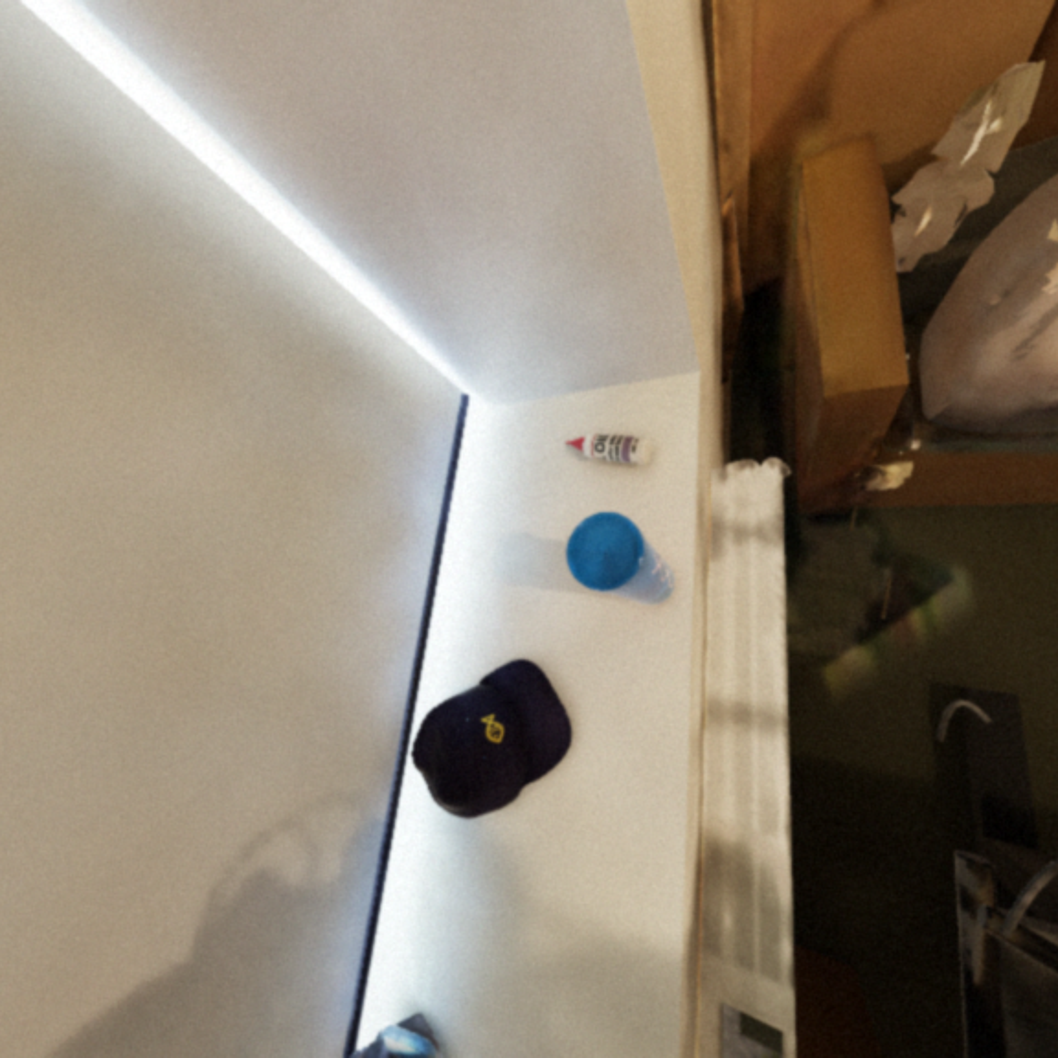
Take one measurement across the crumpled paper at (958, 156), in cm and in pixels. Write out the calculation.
Real size: about 12.2 cm
Opposite edges: (938, 141), (993, 183)
Size in pixels = sqrt((993 - 938)^2 + (183 - 141)^2) = 69 px
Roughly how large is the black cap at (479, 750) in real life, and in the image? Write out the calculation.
Real size: about 22.6 cm
Opposite edges: (426, 783), (560, 701)
Size in pixels = sqrt((560 - 426)^2 + (783 - 701)^2) = 157 px
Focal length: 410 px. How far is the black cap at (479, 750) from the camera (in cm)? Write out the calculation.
Distance from the camera = focal length * real size / size in pixels = 410 * 22.6 / 157 = 59.0 cm
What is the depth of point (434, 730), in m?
0.608
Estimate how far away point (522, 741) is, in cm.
59.2
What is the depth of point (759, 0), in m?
0.617
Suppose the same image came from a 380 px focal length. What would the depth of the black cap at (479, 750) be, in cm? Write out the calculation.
Distance from the camera = focal length * real size / size in pixels = 380 * 22.6 / 157 = 54.7 cm
